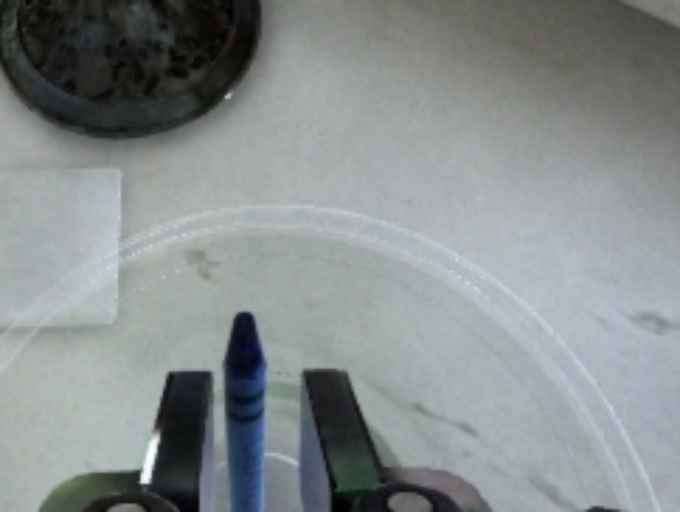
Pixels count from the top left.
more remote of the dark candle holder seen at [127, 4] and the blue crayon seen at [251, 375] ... dark candle holder
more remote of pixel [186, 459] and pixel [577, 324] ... pixel [577, 324]
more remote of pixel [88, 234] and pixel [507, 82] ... pixel [507, 82]
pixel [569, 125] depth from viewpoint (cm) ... 24.2
